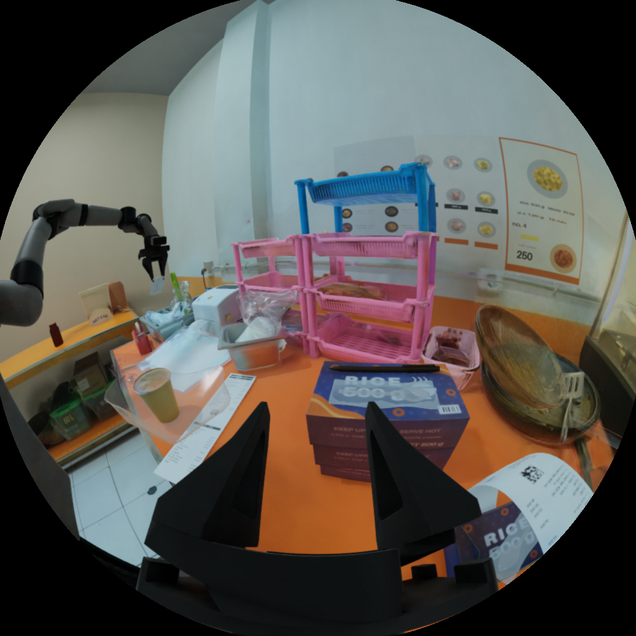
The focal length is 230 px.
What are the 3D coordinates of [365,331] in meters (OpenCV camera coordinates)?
(0.150, 0.042, 0.702)

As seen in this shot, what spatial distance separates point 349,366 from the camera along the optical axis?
0.281m

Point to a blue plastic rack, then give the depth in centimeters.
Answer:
(420,189), 33.6 centimeters

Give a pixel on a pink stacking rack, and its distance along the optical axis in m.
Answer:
(348, 334), 0.734 m

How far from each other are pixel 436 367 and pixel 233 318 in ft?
2.217

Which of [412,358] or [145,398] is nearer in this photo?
[145,398]

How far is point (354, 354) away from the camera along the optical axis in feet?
1.832

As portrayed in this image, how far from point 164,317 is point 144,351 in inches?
6.06

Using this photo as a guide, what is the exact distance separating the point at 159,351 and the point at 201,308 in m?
0.218

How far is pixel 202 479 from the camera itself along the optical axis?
5.3 cm

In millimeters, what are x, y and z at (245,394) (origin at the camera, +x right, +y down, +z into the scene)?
(-166, 175, 481)

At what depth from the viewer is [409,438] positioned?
20.2 centimetres

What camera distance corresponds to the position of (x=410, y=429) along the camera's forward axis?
196 mm

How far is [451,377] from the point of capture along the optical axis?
24.4cm

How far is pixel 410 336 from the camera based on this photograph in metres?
0.620

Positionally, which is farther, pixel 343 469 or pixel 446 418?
pixel 343 469

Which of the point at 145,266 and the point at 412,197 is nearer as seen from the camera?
the point at 412,197

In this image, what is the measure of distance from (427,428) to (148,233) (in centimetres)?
80.5

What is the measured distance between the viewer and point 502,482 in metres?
0.103

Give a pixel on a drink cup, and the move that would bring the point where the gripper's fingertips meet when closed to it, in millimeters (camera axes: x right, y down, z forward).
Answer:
(157,391), offset (-308, 92, 227)

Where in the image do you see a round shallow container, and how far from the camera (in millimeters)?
(511, 356), 383 millimeters
